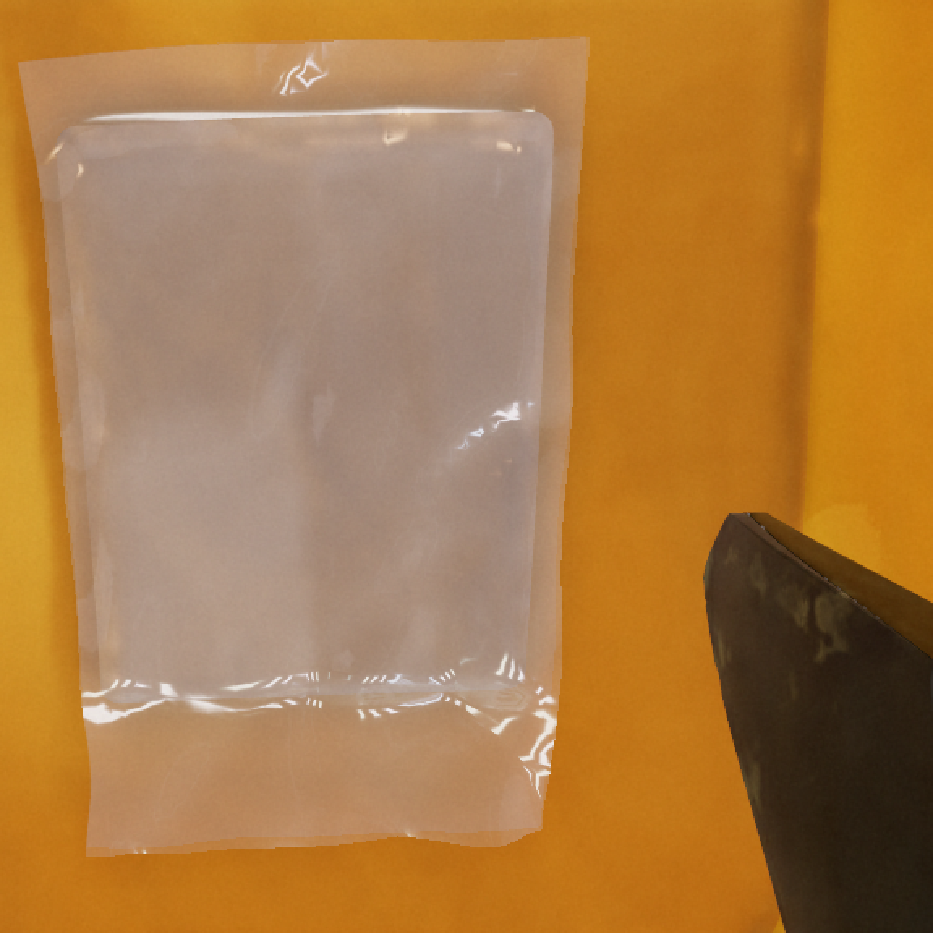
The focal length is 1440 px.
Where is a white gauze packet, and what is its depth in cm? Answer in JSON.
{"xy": [279, 378], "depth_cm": 19.9}
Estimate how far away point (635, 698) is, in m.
0.225
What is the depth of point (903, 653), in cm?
10.6
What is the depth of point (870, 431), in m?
0.188
